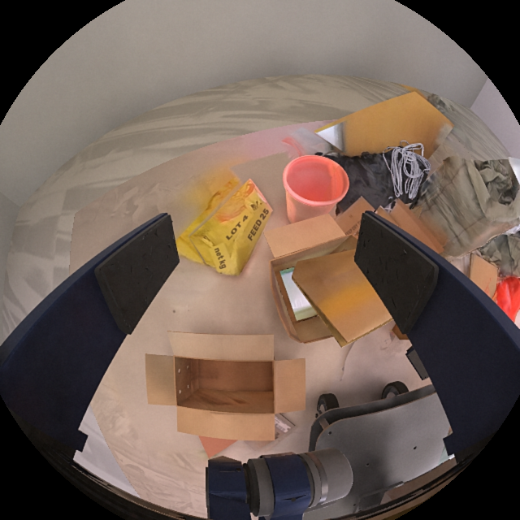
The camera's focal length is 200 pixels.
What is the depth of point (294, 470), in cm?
9.5
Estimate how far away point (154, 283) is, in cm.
7.1
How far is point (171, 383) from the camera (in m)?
0.519
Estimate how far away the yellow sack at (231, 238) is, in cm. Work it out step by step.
Actual size: about 41.4 cm
Endpoints: (206, 263), (268, 203)
Apparent size = sqrt((268 - 206)^2 + (263 - 203)^2) = 86 px
Distance from the camera = focal length * actual size / apparent size = 200 * 41.4 / 86 = 96.3 cm
